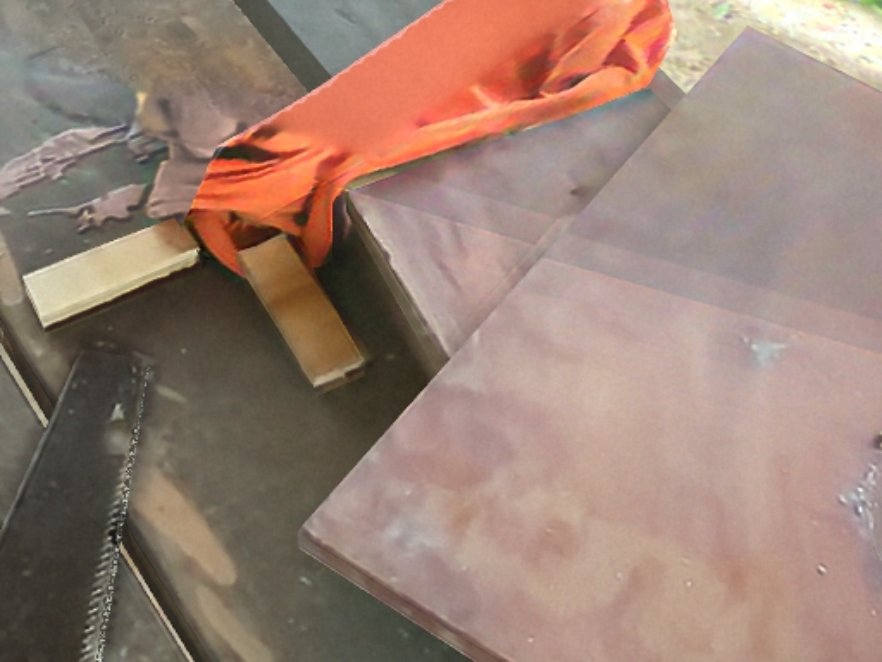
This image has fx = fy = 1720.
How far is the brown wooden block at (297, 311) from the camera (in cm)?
82.8
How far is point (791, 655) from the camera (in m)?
0.638
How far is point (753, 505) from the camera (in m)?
0.678
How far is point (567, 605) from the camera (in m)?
0.649
